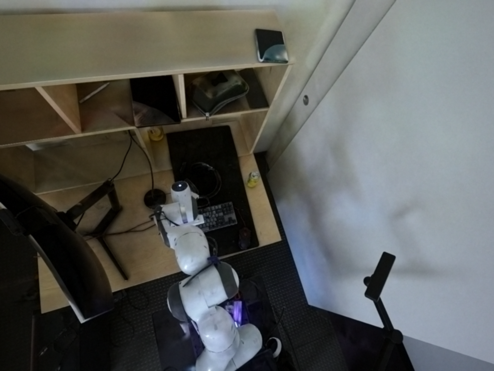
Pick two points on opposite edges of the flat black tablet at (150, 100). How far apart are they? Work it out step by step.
Physical span ≈ 17.8 cm
Edges: (132, 103), (177, 98)
Span in pixels = √((177 - 132)² + (103 - 98)²) = 45 px
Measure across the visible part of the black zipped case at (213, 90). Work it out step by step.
Physical span ≈ 22.5 cm
Edges: (194, 105), (238, 73)
Span in pixels = √((238 - 194)² + (105 - 73)²) = 54 px
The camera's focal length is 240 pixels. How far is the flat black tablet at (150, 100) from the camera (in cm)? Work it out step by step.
Depth = focal length × physical span / span in pixels = 240 × 17.8 / 45 = 94.9 cm
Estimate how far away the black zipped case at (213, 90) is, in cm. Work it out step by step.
Depth = focal length × physical span / span in pixels = 240 × 22.5 / 54 = 100.0 cm
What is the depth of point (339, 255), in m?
1.48
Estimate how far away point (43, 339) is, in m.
1.32
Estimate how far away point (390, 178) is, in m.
1.01
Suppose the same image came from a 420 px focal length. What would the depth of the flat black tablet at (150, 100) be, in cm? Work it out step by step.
Depth = focal length × physical span / span in pixels = 420 × 17.8 / 45 = 166.1 cm
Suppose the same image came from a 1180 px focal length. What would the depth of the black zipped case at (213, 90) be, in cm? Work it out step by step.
Depth = focal length × physical span / span in pixels = 1180 × 22.5 / 54 = 491.7 cm
